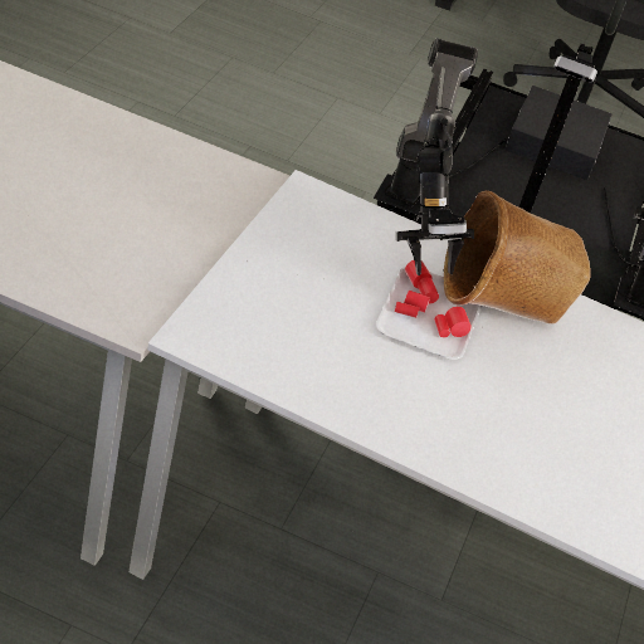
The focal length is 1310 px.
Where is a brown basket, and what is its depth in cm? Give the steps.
Pixel: (540, 252)
Edge pixels: (497, 309), (540, 217)
Apparent size = sqrt((540 - 497)^2 + (309 - 217)^2) = 102 px
Actual size: about 21.5 cm
Distance from the camera = focal length * actual size / apparent size = 1310 * 21.5 / 102 = 276.1 cm
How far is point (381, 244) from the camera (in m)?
2.976
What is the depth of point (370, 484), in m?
3.444
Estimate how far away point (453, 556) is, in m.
3.318
